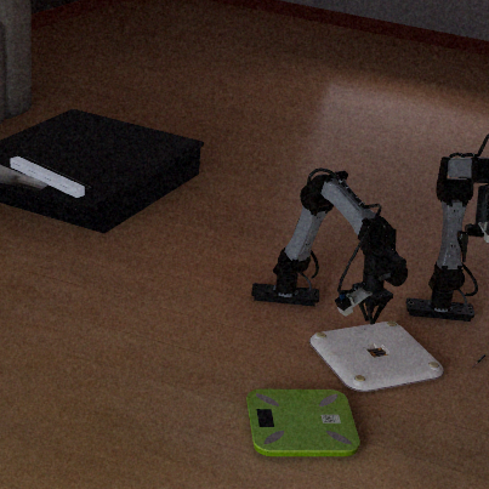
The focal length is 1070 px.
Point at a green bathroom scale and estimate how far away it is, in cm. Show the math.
Pixel: (308, 432)
Edges: (250, 422), (354, 422)
Apparent span = 354 - 250 = 104 px
Physical span ≈ 25.3 cm
Distance from the camera = focal length * physical span / apparent span = 1070 * 25.3 / 104 = 260.3 cm
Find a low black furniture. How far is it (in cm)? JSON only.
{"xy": [91, 142], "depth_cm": 383.6}
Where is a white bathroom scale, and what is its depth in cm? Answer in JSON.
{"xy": [359, 377], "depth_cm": 277.5}
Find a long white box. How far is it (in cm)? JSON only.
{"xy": [32, 168], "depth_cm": 349.0}
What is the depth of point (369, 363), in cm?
285.2
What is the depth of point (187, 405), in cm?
263.6
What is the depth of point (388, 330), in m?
3.02
